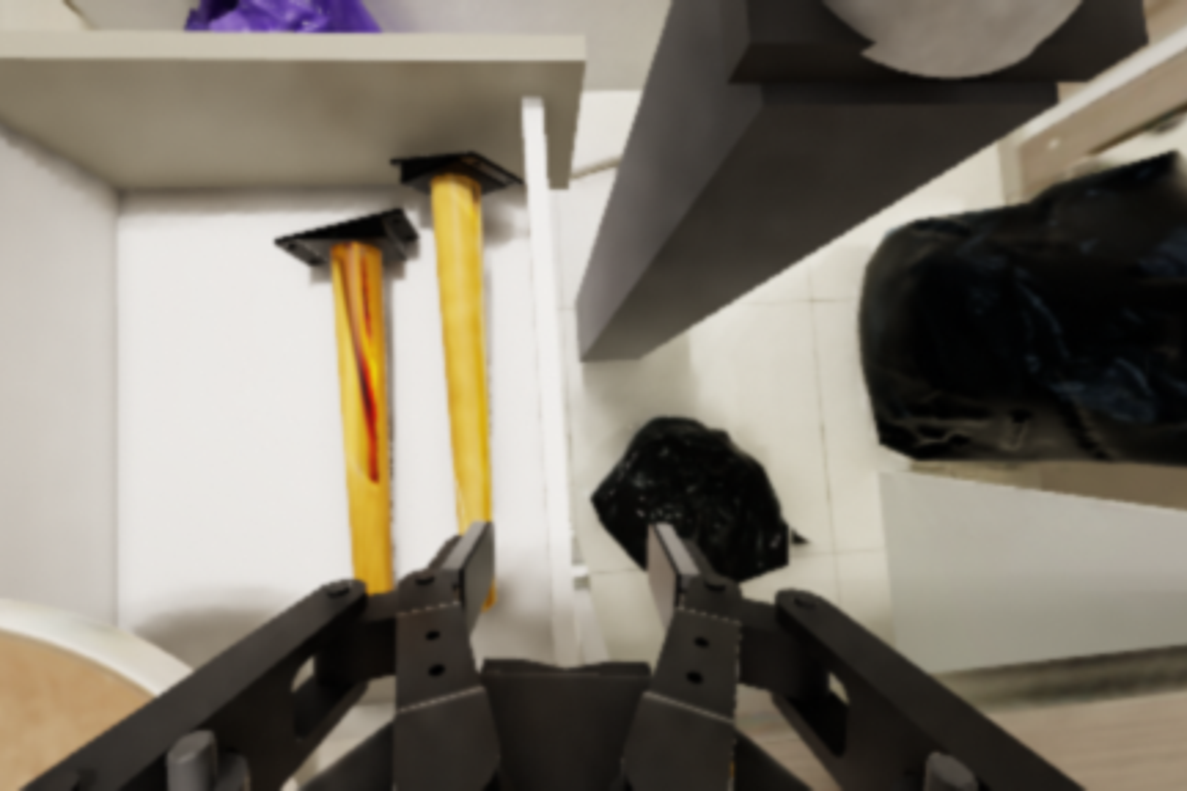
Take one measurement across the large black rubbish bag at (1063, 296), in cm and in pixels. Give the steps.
Real span: about 49.3 cm
Edge pixels: (1063, 181), (1063, 460)
Span in pixels = 460 - 181 = 279 px
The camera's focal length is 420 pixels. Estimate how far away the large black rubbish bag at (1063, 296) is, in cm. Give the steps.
Distance from the camera = focal length * real span / span in pixels = 420 * 49.3 / 279 = 74.2 cm
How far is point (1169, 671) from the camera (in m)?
0.186
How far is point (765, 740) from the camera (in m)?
0.161
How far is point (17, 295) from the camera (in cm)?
24.9
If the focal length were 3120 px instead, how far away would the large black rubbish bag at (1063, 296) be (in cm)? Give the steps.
Distance from the camera = focal length * real span / span in pixels = 3120 * 49.3 / 279 = 551.3 cm
